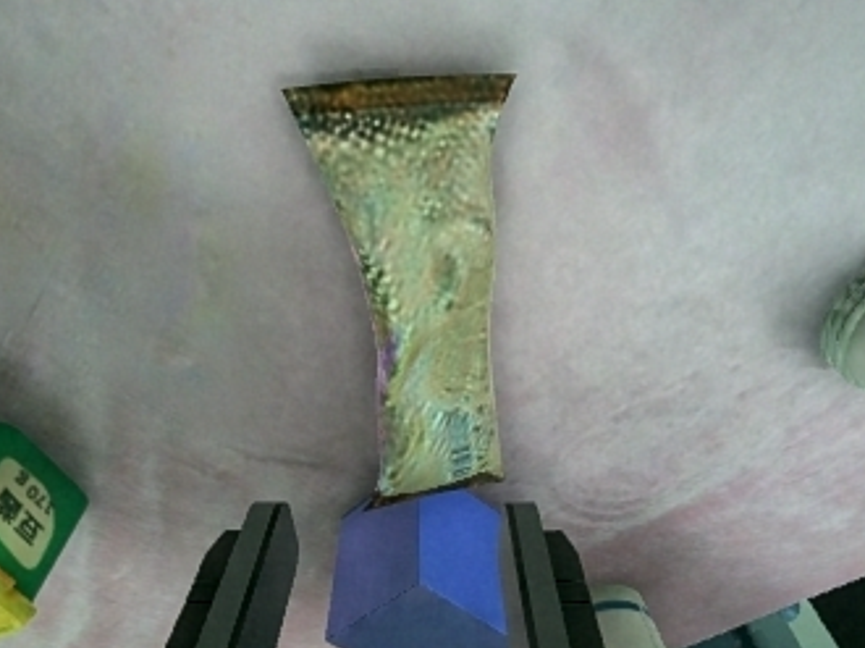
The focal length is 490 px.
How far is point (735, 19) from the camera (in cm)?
16.2
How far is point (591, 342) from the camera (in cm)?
23.0
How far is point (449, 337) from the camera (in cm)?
19.0
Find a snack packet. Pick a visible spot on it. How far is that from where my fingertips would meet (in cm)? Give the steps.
Where the fingertips would meet: pixel (395, 543), depth ≈ 10.7 cm
Snack packet: pixel (436, 434), depth ≈ 20.8 cm
Ahead = object depth - fingertip depth = 20.8 - 10.7 = 10.1 cm
Right of the fingertips ≈ 1.0 cm
Down from the fingertips ≈ 0.0 cm
Total distance = sqrt(ahead^2 + right^2 + down^2) = sqrt(10.1^2 + 1.0^2 + 0.0^2) = 10.1 cm
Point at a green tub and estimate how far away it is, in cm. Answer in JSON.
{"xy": [30, 518], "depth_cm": 25.0}
